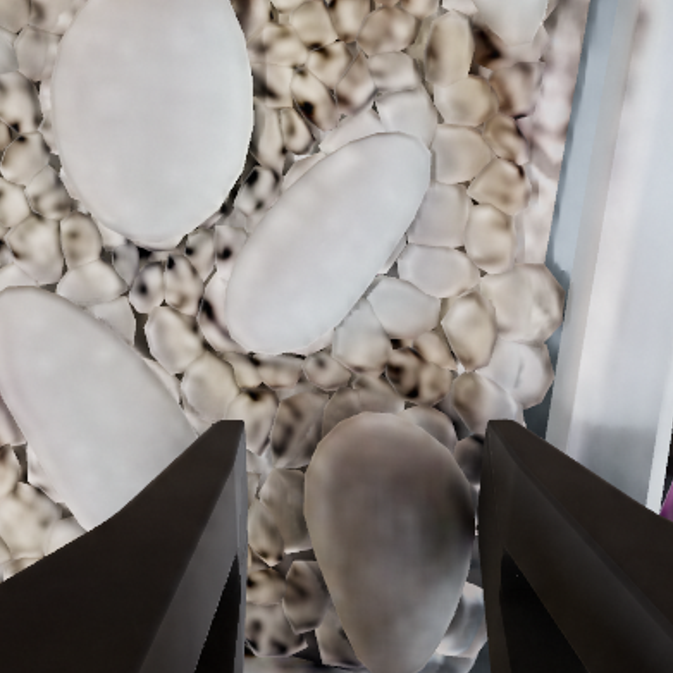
is the point at (97, 446) behind the point at (121, 598) depth-wise
Reply YES or NO. Answer: YES.
How far is the point at (343, 98) from me, looking through this camera? Answer: 0.133 metres.
From this vantage point, how far off is the point at (9, 517)? Answer: 0.140 metres.
